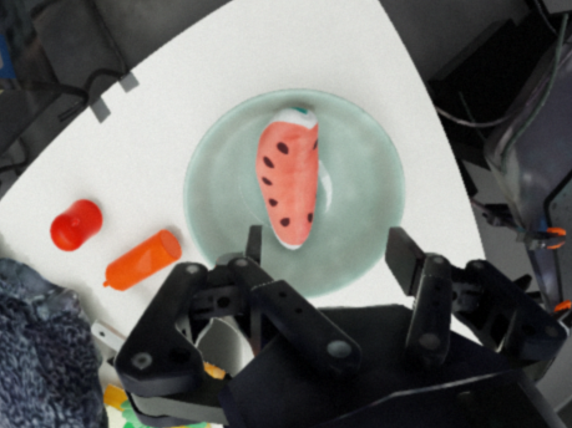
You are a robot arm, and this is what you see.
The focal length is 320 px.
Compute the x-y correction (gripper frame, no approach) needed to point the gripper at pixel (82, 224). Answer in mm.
The in-plane displacement from the gripper axis to pixel (82, 224) amounts to 222 mm left and 41 mm down.
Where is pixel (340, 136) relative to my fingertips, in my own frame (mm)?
Head 29 mm right, 40 mm up and 109 mm forward.
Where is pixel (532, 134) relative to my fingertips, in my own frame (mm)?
Head 293 mm right, 50 mm up and 147 mm forward.
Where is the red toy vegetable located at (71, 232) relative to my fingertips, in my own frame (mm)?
Head 226 mm left, 42 mm down and 84 mm forward.
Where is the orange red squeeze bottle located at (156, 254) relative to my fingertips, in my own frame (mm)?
Head 146 mm left, 75 mm down and 108 mm forward.
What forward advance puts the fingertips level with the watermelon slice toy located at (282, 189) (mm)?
About 88 mm along the axis.
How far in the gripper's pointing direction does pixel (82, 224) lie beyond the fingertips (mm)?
101 mm or so.
